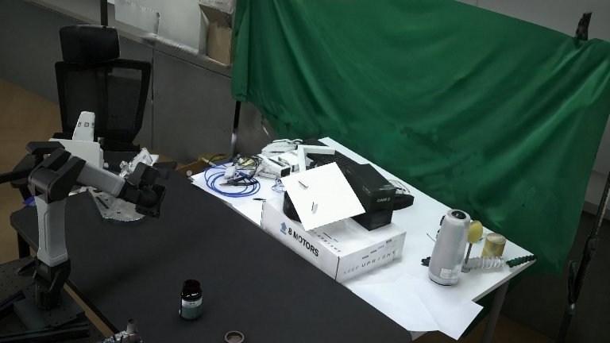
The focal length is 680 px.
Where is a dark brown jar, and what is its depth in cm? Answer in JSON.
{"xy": [188, 312], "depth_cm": 198.0}
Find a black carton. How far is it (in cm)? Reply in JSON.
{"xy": [366, 183], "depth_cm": 239.6}
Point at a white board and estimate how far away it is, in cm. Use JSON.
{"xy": [315, 190], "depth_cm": 242.9}
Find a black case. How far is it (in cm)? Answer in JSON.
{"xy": [376, 217], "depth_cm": 239.0}
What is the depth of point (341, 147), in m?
3.269
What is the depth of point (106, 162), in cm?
331.1
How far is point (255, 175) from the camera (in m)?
2.914
